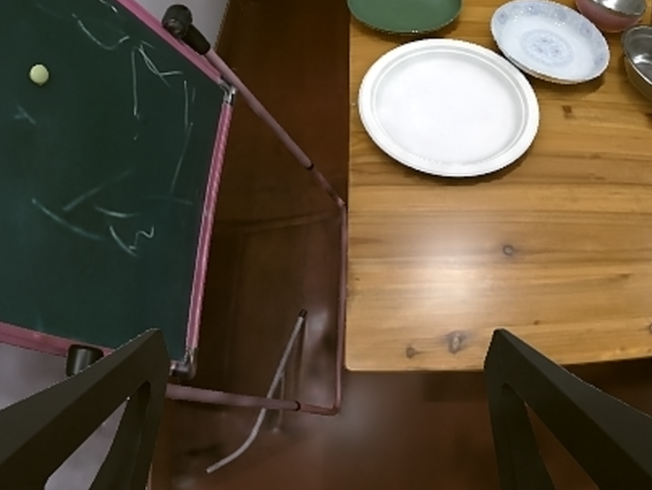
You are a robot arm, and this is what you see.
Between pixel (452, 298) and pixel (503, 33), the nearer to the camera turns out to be pixel (452, 298).
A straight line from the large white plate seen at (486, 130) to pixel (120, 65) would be 51.0 cm long.
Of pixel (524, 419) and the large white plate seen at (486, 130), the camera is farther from the large white plate seen at (486, 130).
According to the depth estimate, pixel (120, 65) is 55.8 cm from the camera.
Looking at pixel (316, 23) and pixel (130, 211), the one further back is pixel (316, 23).
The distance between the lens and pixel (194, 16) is 131.6 cm.
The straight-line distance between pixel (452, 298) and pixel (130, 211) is 42.2 cm.
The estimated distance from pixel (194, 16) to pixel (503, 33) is 111.4 cm.
